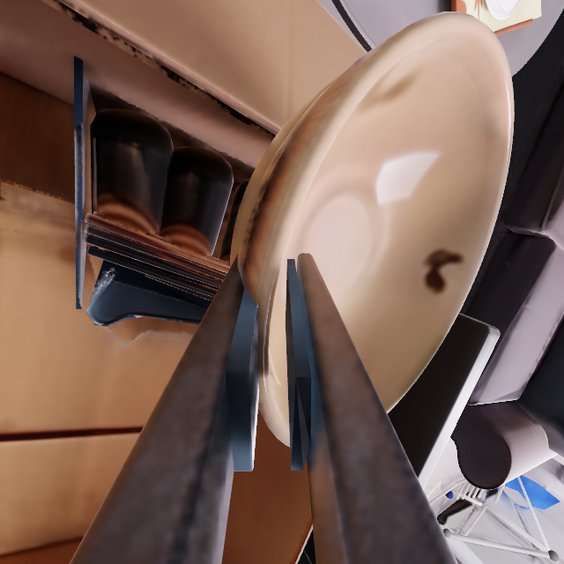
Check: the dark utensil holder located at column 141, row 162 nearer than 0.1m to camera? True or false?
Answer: false
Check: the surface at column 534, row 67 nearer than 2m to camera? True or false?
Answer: true
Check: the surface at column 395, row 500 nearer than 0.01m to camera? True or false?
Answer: false
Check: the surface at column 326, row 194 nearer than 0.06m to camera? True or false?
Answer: false
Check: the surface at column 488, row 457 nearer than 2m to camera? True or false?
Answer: true
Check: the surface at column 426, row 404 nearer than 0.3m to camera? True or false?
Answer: false
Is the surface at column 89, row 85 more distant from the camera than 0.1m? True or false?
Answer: true
